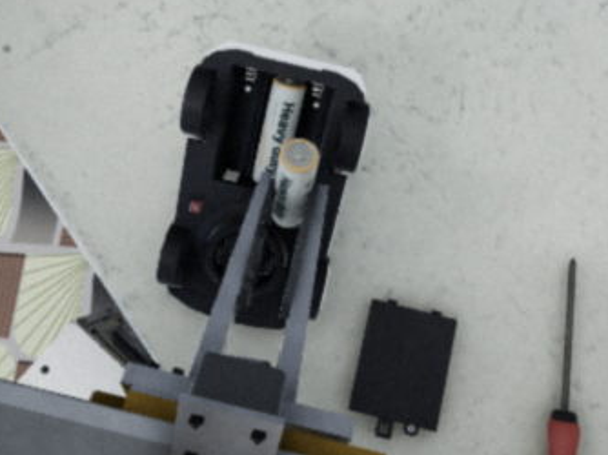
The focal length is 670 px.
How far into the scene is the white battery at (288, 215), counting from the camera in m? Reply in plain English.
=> It's 0.27 m away.
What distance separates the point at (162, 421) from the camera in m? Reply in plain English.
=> Around 0.21 m.
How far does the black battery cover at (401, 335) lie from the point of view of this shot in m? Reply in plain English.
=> Estimated at 0.35 m.
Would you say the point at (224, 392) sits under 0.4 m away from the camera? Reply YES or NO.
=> YES
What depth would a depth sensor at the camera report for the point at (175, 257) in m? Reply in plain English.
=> The depth is 0.31 m.
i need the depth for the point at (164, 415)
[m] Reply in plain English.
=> The point at (164, 415) sits about 0.21 m away.
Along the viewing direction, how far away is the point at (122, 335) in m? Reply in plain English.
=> 0.95 m from the camera.
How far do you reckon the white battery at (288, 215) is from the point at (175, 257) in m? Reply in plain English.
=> Best guess: 0.07 m.
